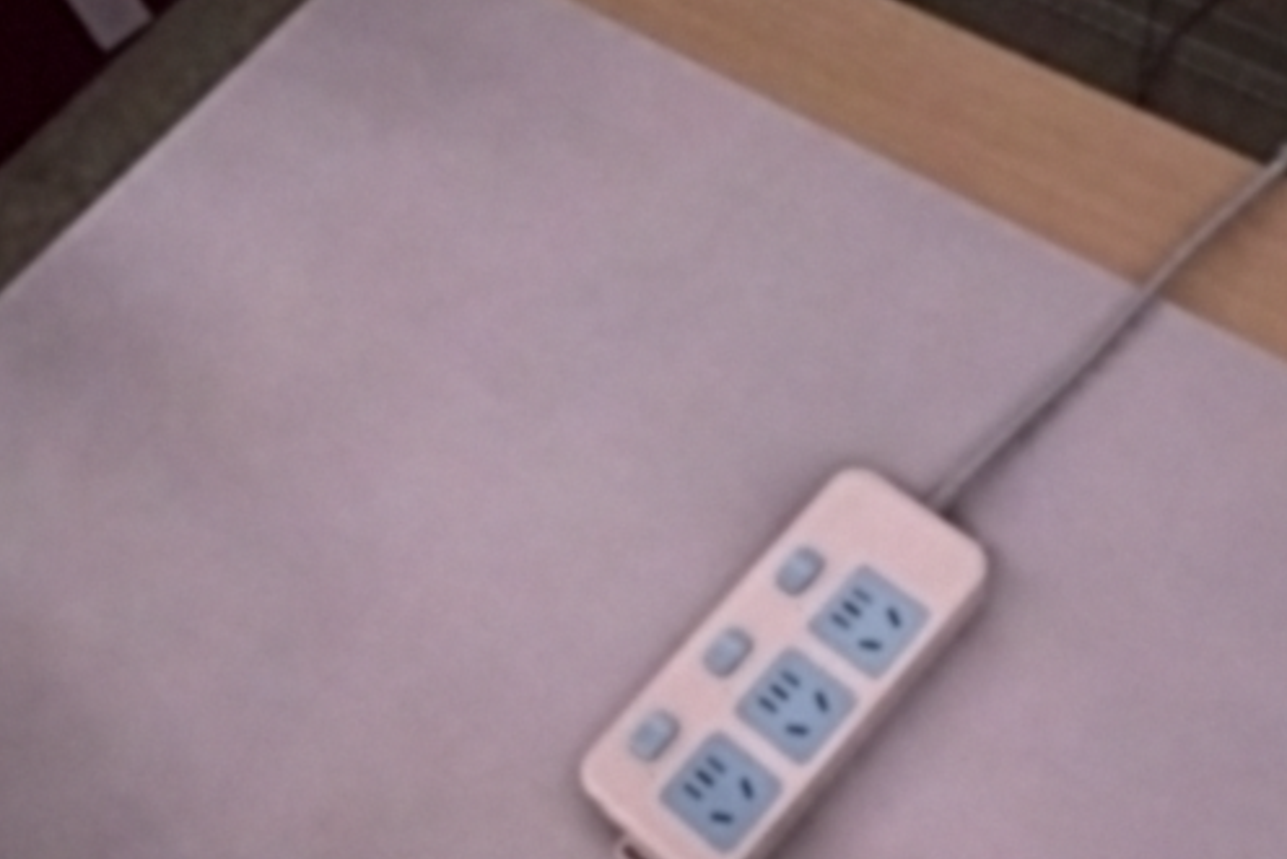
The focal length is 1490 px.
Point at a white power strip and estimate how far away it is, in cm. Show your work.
Position in the image: (810, 634)
Edges: (716, 610), (866, 738)
Apparent size = √((866 - 716)² + (738 - 610)²) = 197 px
Physical size ≈ 7.2 cm
Distance = focal length × physical size / apparent size = 1490 × 7.2 / 197 = 54.5 cm
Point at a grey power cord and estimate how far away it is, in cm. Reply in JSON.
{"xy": [1262, 180], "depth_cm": 62.7}
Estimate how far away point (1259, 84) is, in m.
1.377
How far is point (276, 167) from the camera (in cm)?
74.1
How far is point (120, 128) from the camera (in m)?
1.677
